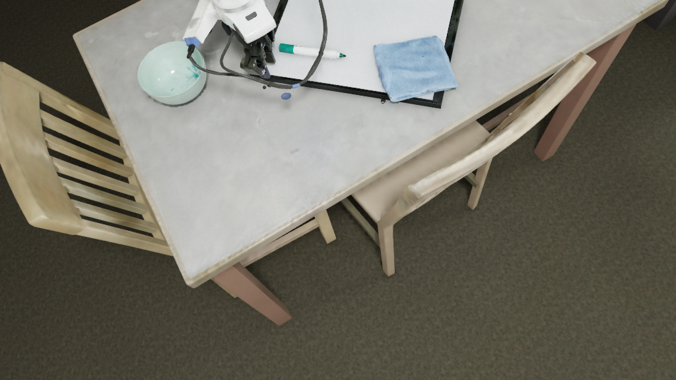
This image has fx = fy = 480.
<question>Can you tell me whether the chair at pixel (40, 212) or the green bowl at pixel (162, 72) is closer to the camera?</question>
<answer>chair</answer>
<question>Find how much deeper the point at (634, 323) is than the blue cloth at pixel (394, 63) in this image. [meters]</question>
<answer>0.5</answer>
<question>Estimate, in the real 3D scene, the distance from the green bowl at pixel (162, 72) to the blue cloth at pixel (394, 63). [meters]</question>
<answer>0.5</answer>
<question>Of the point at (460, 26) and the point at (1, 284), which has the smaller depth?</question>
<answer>point at (460, 26)</answer>
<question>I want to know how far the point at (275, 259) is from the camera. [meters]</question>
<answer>1.7</answer>
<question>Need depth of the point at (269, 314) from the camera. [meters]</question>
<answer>1.5</answer>
